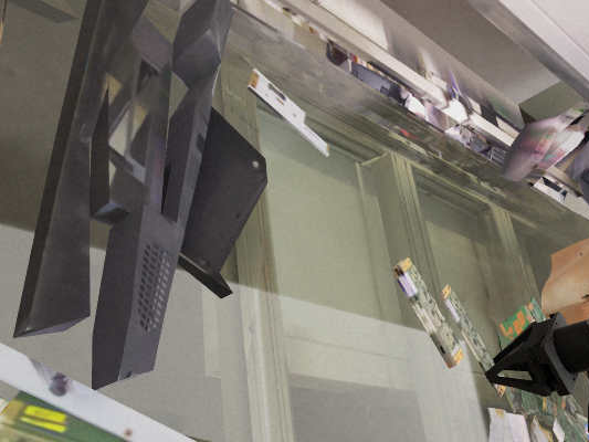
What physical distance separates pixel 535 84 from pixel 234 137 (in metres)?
1.38

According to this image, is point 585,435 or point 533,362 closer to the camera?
point 533,362

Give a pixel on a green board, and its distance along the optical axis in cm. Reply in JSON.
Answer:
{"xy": [461, 324], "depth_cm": 84.5}

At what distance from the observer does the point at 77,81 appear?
0.59 m

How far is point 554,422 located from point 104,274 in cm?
80.4

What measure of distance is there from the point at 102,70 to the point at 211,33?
133 millimetres

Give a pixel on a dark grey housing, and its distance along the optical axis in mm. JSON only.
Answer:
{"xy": [151, 223], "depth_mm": 555}

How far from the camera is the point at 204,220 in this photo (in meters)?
0.65

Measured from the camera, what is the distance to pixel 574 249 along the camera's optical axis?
1.31m

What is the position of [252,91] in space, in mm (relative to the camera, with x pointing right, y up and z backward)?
(-54, 167, -824)

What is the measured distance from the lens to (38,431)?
0.46 m

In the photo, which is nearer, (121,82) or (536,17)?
(121,82)

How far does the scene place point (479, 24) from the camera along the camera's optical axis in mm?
1602

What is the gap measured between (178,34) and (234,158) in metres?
0.17

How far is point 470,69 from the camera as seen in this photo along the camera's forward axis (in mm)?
1751

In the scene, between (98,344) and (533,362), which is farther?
(533,362)

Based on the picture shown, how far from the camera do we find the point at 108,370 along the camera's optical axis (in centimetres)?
49.5

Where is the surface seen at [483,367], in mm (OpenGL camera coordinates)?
(245, -190, -841)

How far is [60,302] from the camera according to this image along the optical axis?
1.584 ft

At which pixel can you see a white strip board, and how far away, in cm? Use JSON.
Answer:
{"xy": [277, 97], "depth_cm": 85.6}
